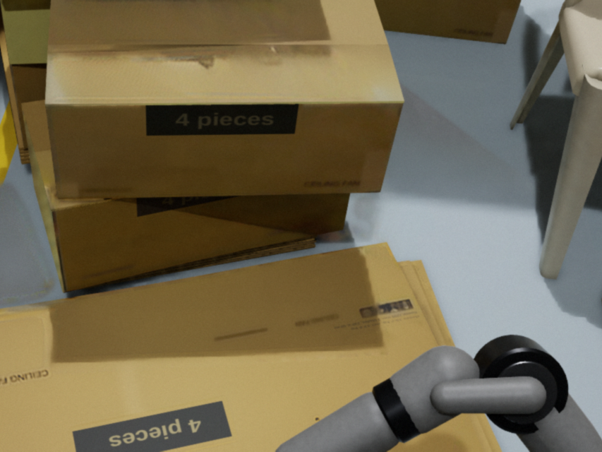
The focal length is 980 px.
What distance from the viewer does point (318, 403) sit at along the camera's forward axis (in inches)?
65.44

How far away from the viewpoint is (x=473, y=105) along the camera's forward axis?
2289 millimetres

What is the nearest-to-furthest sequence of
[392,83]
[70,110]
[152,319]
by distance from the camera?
[70,110] → [392,83] → [152,319]

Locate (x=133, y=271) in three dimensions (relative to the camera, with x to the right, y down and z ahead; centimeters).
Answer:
(-30.4, 8.3, 178.5)

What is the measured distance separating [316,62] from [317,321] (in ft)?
1.567

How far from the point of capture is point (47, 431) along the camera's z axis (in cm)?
157.4

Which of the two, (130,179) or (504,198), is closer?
(130,179)

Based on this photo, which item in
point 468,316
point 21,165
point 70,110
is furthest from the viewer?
point 21,165

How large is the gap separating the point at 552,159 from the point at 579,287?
14.21 inches

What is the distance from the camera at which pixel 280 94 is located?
1.522 meters

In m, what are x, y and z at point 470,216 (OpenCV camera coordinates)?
(0.353, -0.020, 2.049)

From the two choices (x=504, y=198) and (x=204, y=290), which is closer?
(x=204, y=290)

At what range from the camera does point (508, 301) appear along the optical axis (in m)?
1.907

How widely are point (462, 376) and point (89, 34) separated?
0.902m

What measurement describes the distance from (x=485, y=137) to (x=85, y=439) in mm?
1137

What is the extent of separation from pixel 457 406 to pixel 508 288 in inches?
39.86

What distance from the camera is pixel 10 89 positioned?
6.645 feet

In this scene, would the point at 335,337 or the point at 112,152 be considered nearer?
the point at 112,152

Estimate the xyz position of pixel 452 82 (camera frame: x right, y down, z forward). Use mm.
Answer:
(359, -340, 2337)

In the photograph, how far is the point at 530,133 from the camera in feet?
7.360

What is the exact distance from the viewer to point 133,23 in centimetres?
159.9

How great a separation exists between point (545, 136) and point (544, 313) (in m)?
0.517

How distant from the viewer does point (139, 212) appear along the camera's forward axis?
5.491 ft
